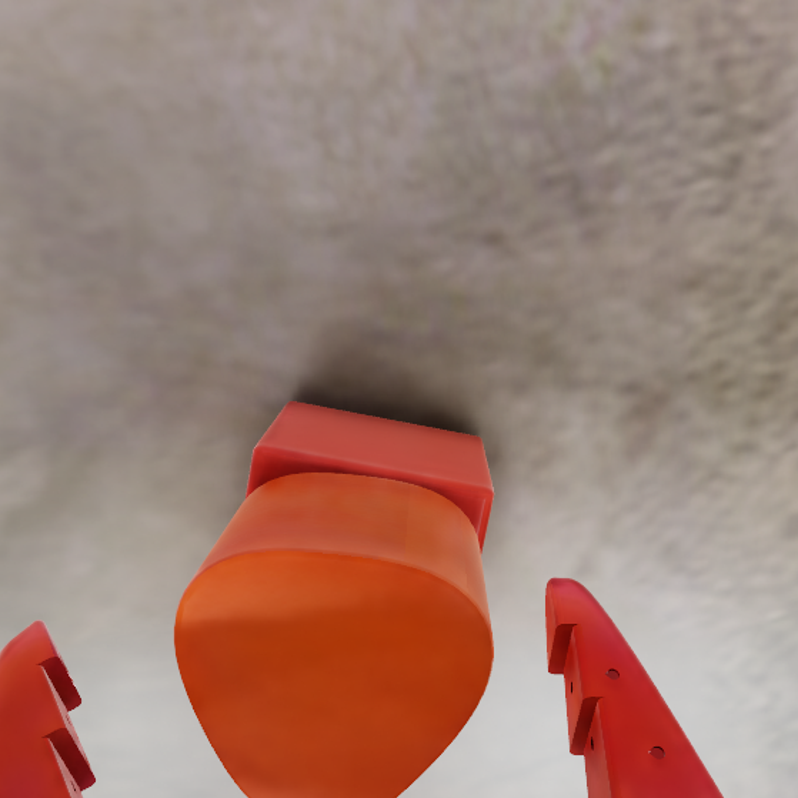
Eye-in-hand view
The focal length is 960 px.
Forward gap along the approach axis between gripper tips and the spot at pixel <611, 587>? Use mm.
Something like 36 mm.
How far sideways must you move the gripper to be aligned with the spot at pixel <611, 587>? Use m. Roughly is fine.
Something like 0.04 m to the right.
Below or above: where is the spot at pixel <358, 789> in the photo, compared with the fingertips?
In the photo, the spot at pixel <358, 789> is below the fingertips.
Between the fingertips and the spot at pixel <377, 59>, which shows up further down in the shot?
In the shot, the fingertips appear further down.
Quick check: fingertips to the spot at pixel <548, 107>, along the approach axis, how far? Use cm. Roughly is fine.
Around 9 cm to go.
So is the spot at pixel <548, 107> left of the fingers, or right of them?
It's right for the spot at pixel <548, 107>.
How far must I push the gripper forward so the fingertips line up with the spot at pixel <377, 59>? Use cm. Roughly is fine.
Around 9 cm to go.
